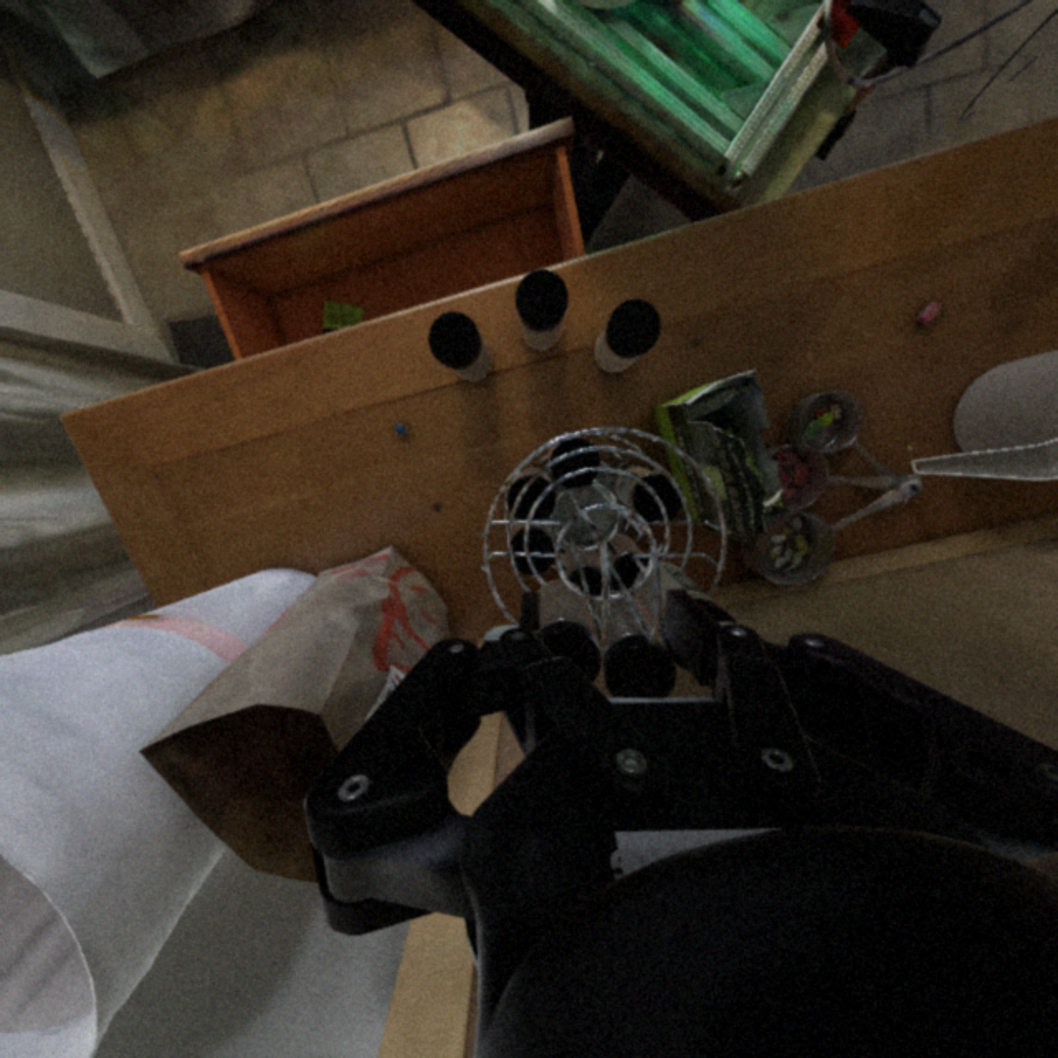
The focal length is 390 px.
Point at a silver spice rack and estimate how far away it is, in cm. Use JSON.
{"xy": [581, 523], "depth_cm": 44.7}
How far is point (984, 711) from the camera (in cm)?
25.3
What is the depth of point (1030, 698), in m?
0.254
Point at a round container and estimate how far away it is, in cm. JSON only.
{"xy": [789, 572], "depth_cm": 45.2}
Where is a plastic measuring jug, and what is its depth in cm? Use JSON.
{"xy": [1009, 405], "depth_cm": 35.8}
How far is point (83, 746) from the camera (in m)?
0.205
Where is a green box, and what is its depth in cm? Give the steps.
Location: (675, 419)
Edges: (702, 386), (751, 535)
Size in the image = √((751 − 702)² + (535 − 386)²) = 157 px
True size ≈ 13.4 cm
Distance from the camera = focal length × true size ÷ size in the image = 390 × 13.4 ÷ 157 = 33.3 cm
